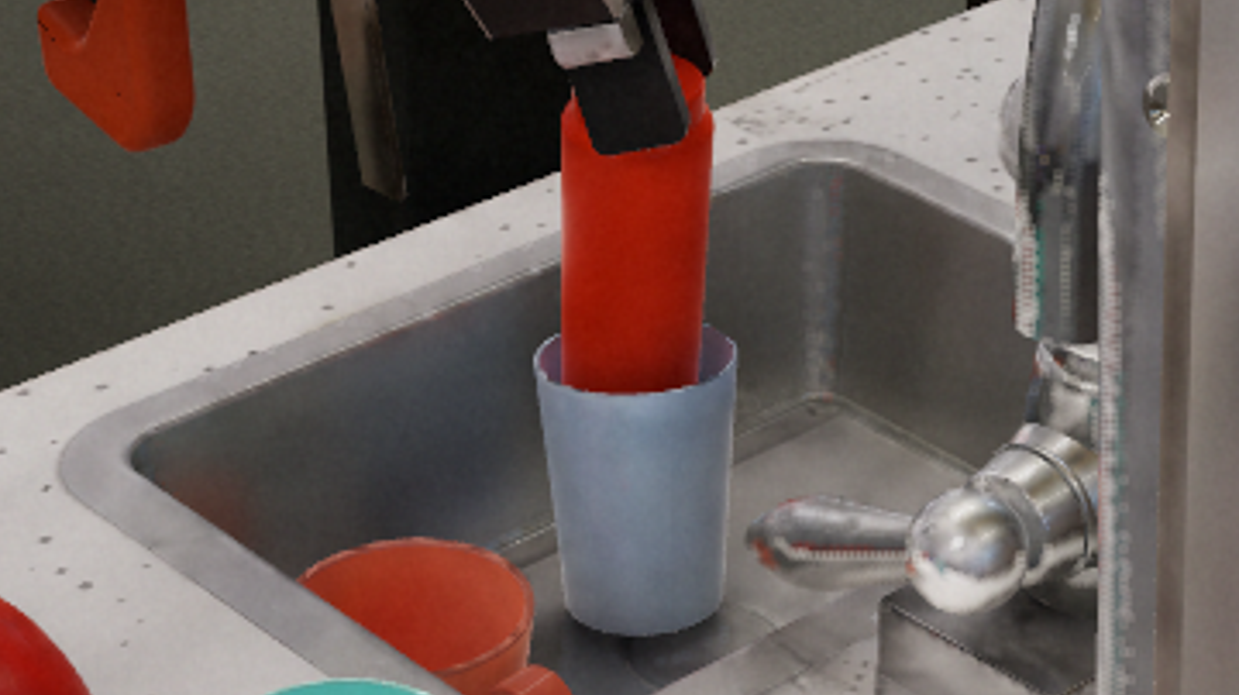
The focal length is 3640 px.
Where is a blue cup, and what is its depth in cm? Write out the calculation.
Position in the image: (652, 521)
Endpoints: (551, 488), (728, 476)
Size in the image = √((728 − 551)² + (488 − 476)²) = 177 px
True size ≈ 4.2 cm
Distance from the camera = focal length × true size / size in the image = 3640 × 4.2 / 177 = 86.4 cm
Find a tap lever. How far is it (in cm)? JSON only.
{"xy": [1044, 528], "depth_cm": 71.4}
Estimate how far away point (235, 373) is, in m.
0.856
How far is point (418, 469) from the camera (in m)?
0.888
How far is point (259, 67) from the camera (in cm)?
232.0
